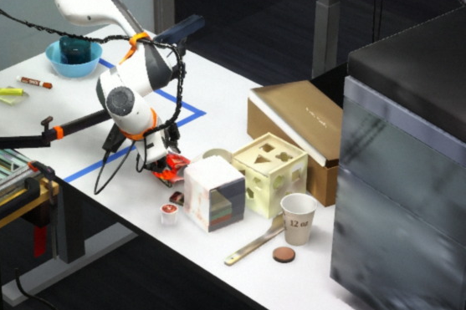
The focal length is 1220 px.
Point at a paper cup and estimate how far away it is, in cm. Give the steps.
Position in the image: (300, 207)
Opposite edges: (288, 243), (301, 193)
Apparent span = √((301 - 288)² + (243 - 193)²) = 52 px
Physical span ≈ 12.9 cm
Depth = focal length · physical span / apparent span = 1220 · 12.9 / 52 = 302.7 cm
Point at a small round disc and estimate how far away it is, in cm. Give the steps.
Position in the image: (286, 257)
Opposite edges: (272, 254), (295, 254)
Apparent span = 295 - 272 = 23 px
Physical span ≈ 5.4 cm
Depth = focal length · physical span / apparent span = 1220 · 5.4 / 23 = 286.4 cm
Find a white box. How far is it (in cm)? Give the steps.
Position in the image: (232, 202)
Opposite edges: (214, 155), (214, 231)
Apparent span = 231 - 155 = 76 px
Physical span ≈ 19.7 cm
Depth = focal length · physical span / apparent span = 1220 · 19.7 / 76 = 316.2 cm
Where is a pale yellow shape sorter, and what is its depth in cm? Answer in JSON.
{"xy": [246, 160], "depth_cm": 312.4}
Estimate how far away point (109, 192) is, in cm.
323.2
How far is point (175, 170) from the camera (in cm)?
320.7
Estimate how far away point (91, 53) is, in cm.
382.4
